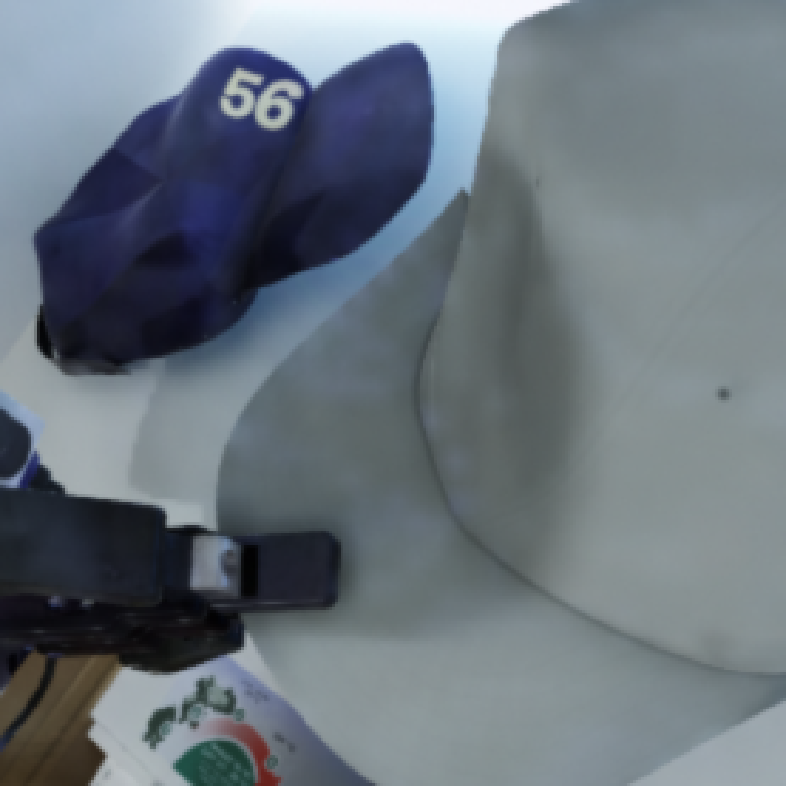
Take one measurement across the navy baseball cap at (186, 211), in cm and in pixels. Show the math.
Physical size ≈ 26.3 cm
Opposite edges: (39, 304), (428, 62)
Apparent size = sqrt((428 - 39)^2 + (304 - 62)^2) = 458 px
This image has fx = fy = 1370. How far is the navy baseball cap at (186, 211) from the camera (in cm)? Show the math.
Distance = focal length * physical size / apparent size = 1370 * 26.3 / 458 = 78.7 cm
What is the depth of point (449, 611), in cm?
37.4
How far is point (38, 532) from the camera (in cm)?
37.7
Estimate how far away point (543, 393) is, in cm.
33.3
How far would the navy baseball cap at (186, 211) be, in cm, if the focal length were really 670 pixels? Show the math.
Distance = focal length * physical size / apparent size = 670 * 26.3 / 458 = 38.5 cm
